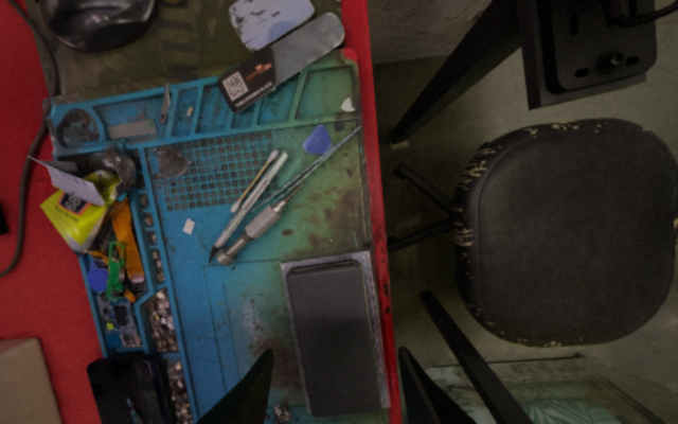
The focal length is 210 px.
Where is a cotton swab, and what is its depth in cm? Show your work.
Pixel: (274, 151)
Edge pixels: (231, 211), (277, 148)
Size in pixels = sqrt((277 - 231)^2 + (211 - 148)^2) = 78 px
Real size ≈ 7.6 cm
Distance = focal length * real size / size in pixels = 210 * 7.6 / 78 = 20.5 cm
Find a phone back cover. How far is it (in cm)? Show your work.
Pixel: (326, 338)
Edge pixels: (298, 347), (371, 336)
Size in pixels = sqrt((371 - 298)^2 + (347 - 336)^2) = 74 px
Real size ≈ 7.1 cm
Distance = focal length * real size / size in pixels = 210 * 7.1 / 74 = 20.1 cm
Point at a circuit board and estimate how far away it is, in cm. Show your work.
Pixel: (124, 316)
Edge pixels: (115, 301), (124, 347)
Size in pixels = sqrt((124 - 115)^2 + (347 - 301)^2) = 47 px
Real size ≈ 5.1 cm
Distance = focal length * real size / size in pixels = 210 * 5.1 / 47 = 22.8 cm
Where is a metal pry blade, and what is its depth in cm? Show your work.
Pixel: (241, 87)
Edge pixels: (225, 99), (338, 19)
Size in pixels = sqrt((338 - 225)^2 + (99 - 19)^2) = 138 px
Real size ≈ 11.9 cm
Distance = focal length * real size / size in pixels = 210 * 11.9 / 138 = 18.1 cm
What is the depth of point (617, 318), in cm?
39.7
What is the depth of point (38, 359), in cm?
23.8
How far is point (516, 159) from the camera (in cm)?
37.3
